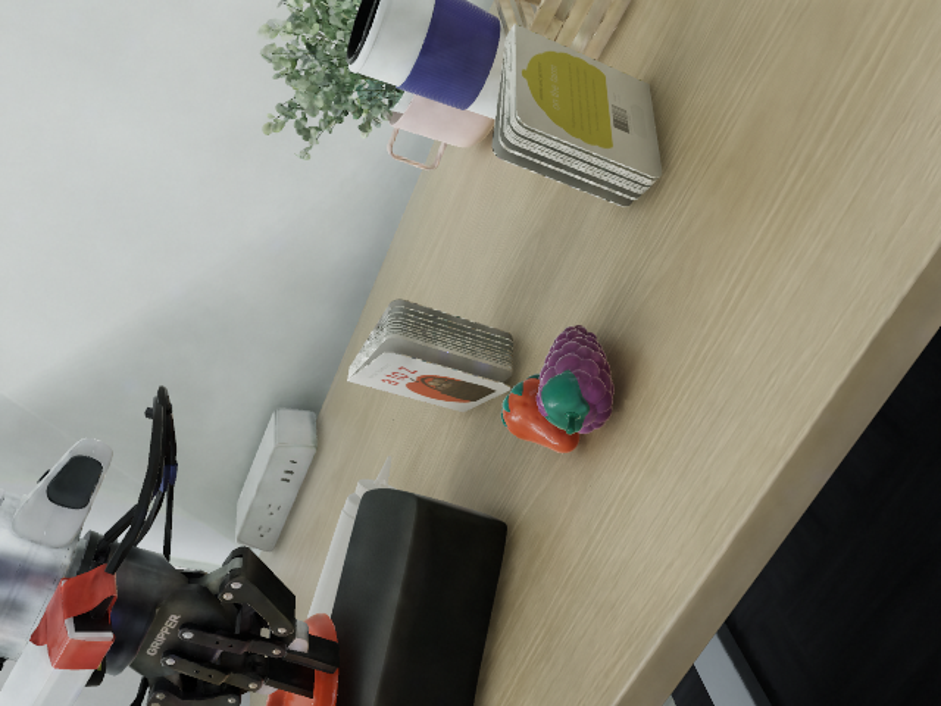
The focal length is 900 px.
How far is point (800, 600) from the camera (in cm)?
138.1
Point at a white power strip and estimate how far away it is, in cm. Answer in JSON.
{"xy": [284, 475], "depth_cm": 115.7}
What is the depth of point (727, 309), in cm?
44.9
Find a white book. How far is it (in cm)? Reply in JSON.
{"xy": [587, 102], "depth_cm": 54.5}
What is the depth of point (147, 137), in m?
1.01
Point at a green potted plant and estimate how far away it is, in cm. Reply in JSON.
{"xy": [327, 84], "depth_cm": 84.0}
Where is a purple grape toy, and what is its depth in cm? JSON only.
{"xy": [566, 365], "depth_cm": 50.6}
